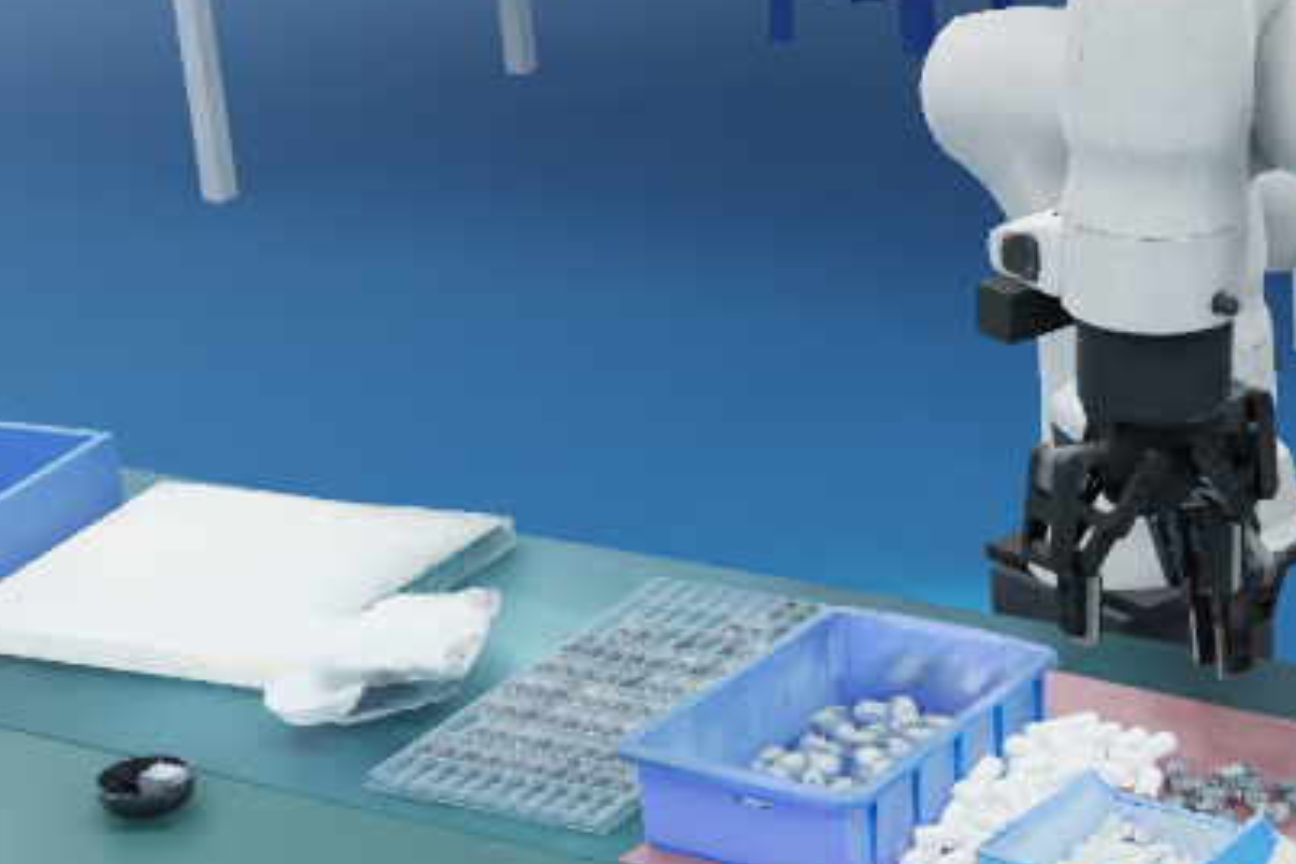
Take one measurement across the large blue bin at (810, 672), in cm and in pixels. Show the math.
Physical span ~ 25.6 cm
Opposite edges: (684, 853), (1019, 638)
Span in pixels = sqrt((1019 - 684)**2 + (853 - 638)**2) = 398 px
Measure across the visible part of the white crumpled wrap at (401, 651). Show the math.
Physical span ~ 14.6 cm
Opposite edges: (274, 681), (492, 631)
Span in pixels = sqrt((492 - 274)**2 + (681 - 631)**2) = 224 px
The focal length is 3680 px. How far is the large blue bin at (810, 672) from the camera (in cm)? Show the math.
Distance from the camera = focal length * physical span / span in pixels = 3680 * 25.6 / 398 = 236.7 cm
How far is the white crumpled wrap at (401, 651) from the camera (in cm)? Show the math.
Distance from the camera = focal length * physical span / span in pixels = 3680 * 14.6 / 224 = 239.9 cm
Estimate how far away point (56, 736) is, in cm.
239.1
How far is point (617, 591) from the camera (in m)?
2.575
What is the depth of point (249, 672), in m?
2.439
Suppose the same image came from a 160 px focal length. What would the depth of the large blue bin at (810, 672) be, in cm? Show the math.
Distance from the camera = focal length * physical span / span in pixels = 160 * 25.6 / 398 = 10.3 cm
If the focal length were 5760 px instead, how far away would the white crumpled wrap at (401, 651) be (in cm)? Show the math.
Distance from the camera = focal length * physical span / span in pixels = 5760 * 14.6 / 224 = 375.4 cm
